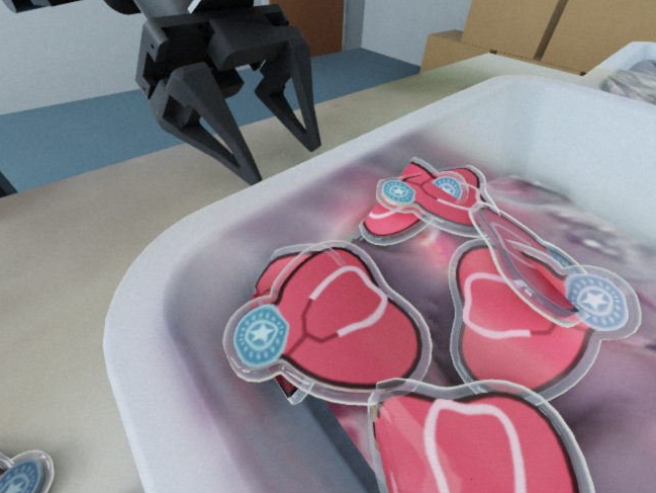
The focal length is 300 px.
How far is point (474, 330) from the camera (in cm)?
10.6
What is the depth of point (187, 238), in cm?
10.2
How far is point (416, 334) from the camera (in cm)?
9.0
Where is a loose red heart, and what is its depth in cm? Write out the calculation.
Location: (350, 345)
Endpoints: (273, 282), (380, 401)
Span in the image = sqrt((380 - 273)^2 + (401 - 282)^2) = 160 px
Real span ≈ 4.7 cm
Distance = focal length * real span / span in the image = 300 * 4.7 / 160 = 8.8 cm
